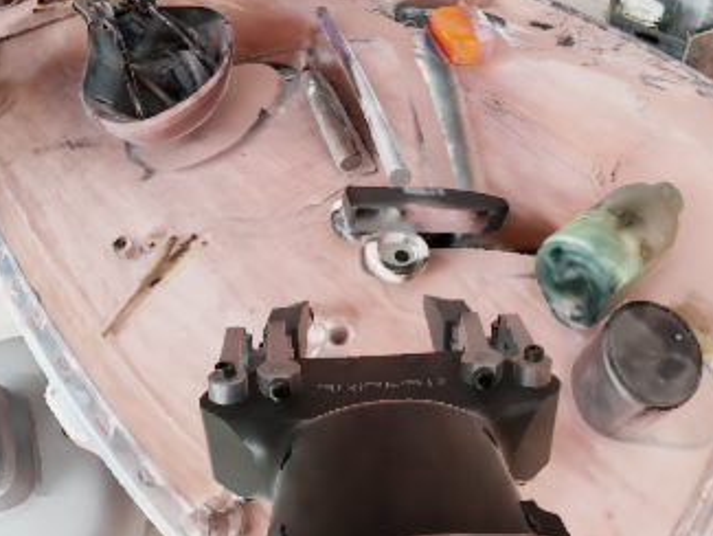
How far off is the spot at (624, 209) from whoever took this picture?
The depth is 28.0 cm.
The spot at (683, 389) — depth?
About 21.9 cm.
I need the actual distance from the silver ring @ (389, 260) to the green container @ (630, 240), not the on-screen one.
Around 15.1 cm, point to point.
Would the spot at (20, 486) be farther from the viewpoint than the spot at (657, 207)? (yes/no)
Yes
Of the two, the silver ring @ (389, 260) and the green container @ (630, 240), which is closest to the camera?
The green container is closer.
